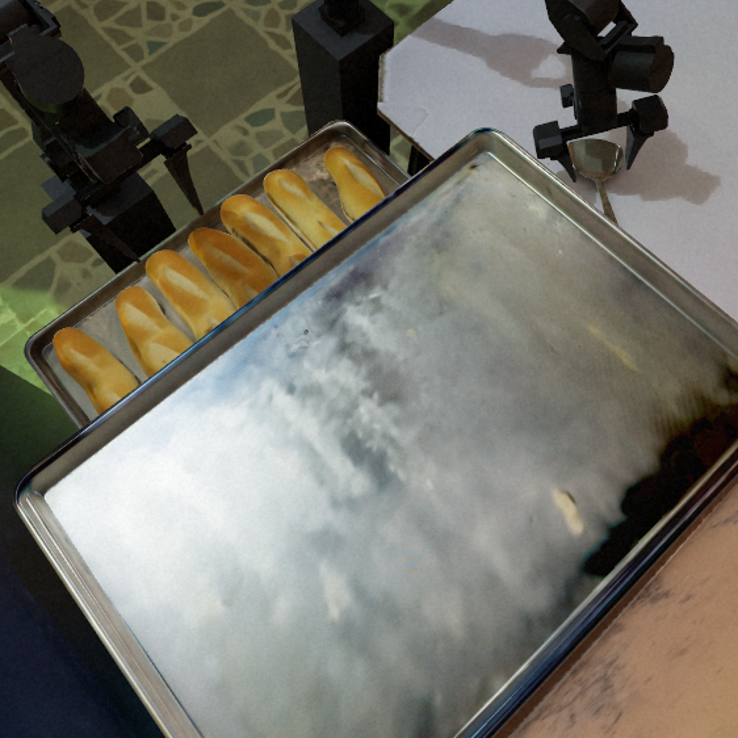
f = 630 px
> If you measured straight from the golden baguette at pixel column 302, row 218 to pixel column 300, row 166 with a ruler, what would you get?
15.4 cm
> Say which is more distant from the camera: the golden baguette at pixel column 302, row 218 or pixel column 523, row 347.
The golden baguette at pixel column 302, row 218
> How far is pixel column 729, row 36 from where the picture was taken?
118.2 cm
> what depth is the metal spatula at pixel column 592, row 158 at
109.8 cm
> For pixel column 729, row 311 and pixel column 504, row 628, whose distance to the camera is larger?
Pixel column 729, row 311
